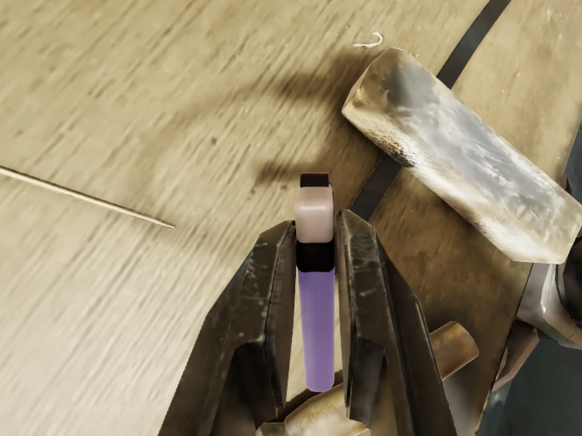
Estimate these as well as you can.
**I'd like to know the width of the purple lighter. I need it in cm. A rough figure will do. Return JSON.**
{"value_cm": 1}

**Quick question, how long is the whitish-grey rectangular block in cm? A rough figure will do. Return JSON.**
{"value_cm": 18}

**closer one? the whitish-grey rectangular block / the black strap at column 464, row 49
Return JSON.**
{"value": "whitish-grey rectangular block"}

